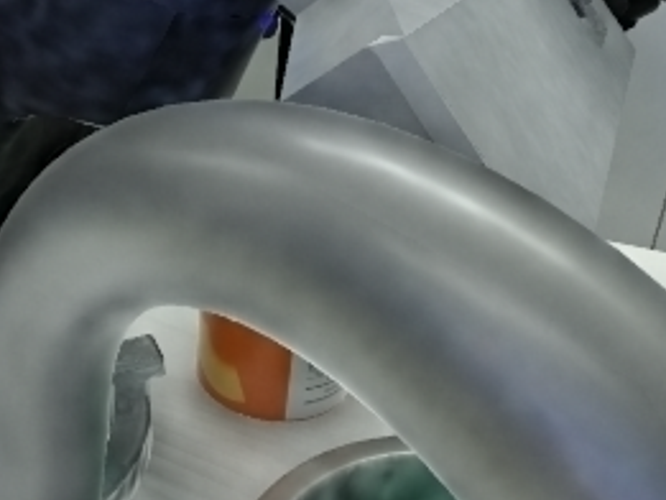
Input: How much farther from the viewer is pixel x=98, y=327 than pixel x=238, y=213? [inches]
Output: 0.9 inches
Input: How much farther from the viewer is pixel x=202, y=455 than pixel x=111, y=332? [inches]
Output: 7.1 inches
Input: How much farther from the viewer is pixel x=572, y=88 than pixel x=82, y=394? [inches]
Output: 1.3 inches
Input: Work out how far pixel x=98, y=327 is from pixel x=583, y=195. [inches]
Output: 2.5 inches
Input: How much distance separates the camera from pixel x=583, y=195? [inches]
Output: 3.9 inches
